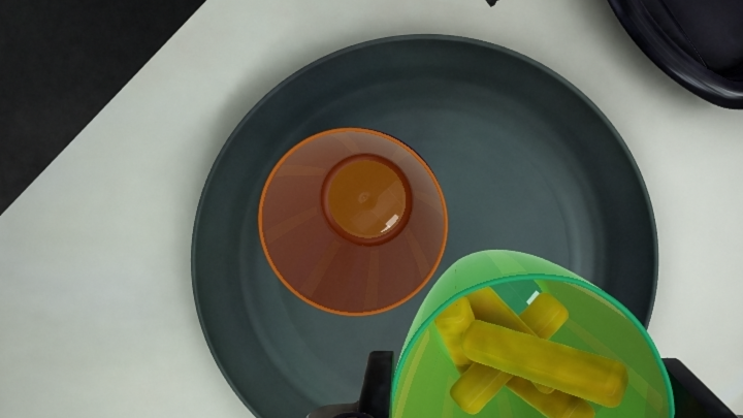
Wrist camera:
For the tool tip to get to the orange cup at (389, 224), move it four centimetres left, one centimetre up and fifteen centimetres forward.
Of point (482, 346) and point (566, 44), the one the claw is nearest to is point (482, 346).
